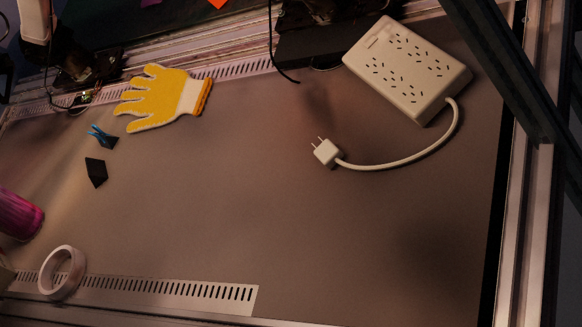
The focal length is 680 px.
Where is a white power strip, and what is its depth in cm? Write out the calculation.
Location: (403, 80)
Opposite edges: (384, 96), (428, 41)
Apparent size = √((428 - 384)² + (96 - 41)²) = 70 px
True size ≈ 9.0 cm
Depth = focal length · true size / apparent size = 680 · 9.0 / 70 = 87.4 cm
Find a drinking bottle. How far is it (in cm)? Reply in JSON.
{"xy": [0, 201], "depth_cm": 118.7}
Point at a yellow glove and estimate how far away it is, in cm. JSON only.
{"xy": [182, 89], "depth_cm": 117.5}
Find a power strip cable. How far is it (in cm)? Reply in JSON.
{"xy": [328, 159], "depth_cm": 88.2}
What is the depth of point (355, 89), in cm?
94.1
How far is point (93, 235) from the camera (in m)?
1.139
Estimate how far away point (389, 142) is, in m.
0.858
